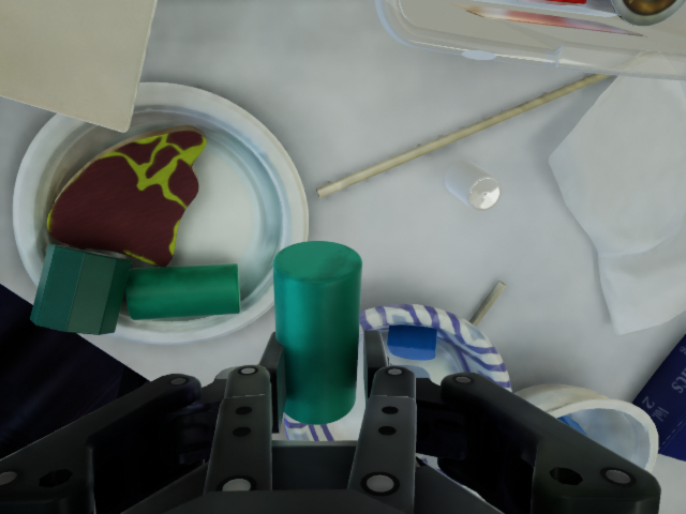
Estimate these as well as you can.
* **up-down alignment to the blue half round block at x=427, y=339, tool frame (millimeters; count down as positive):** +39
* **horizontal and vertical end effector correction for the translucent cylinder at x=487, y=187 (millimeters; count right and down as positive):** [+88, -57]
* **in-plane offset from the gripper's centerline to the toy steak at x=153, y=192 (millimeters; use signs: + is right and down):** [-93, -56]
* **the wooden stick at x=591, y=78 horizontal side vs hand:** right
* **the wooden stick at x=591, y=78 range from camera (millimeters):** 310
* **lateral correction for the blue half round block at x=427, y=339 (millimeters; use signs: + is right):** +59
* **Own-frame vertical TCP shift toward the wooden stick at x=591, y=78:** up
